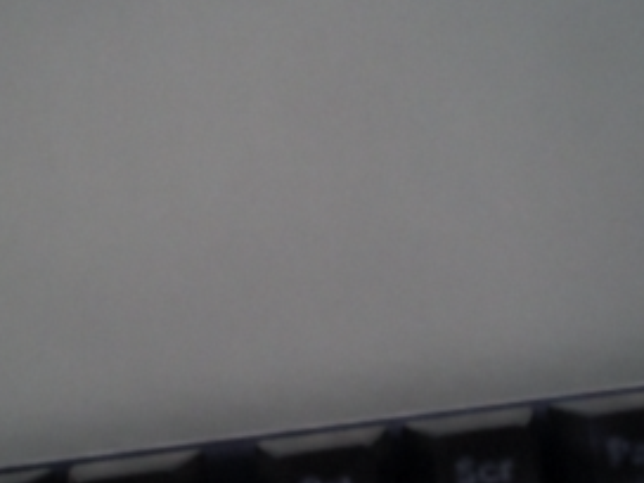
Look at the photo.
In this image, which is closer: point (278, 150) or point (488, 458)?
point (488, 458)
Tell me how far into the scene point (287, 297) sits, measured from the camera. Answer in centimeters. Round it.
17 centimetres
What depth would a depth sensor at the camera report for point (15, 110)? Answer in centimeters. Round it.
17 centimetres
Estimate the distance between the camera and point (188, 91). Answer in centimeters. Round it.
17 centimetres
Could you estimate how far point (278, 140) is from the camera? Answer in centimeters. Round it.
17 centimetres
